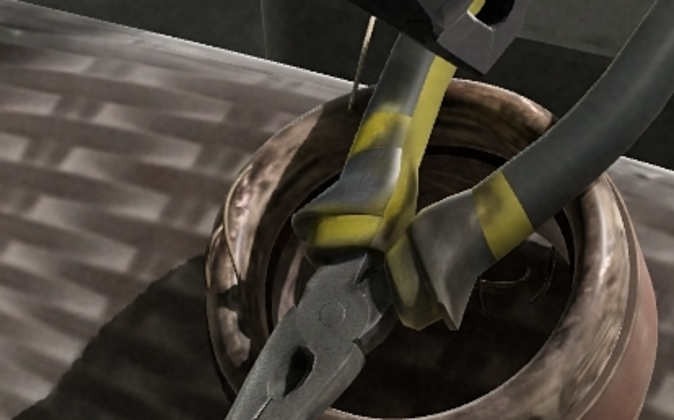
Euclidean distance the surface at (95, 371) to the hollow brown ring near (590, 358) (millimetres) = 144
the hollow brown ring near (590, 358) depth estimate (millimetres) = 897
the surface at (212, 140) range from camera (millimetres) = 1015
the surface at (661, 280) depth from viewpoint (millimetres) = 969
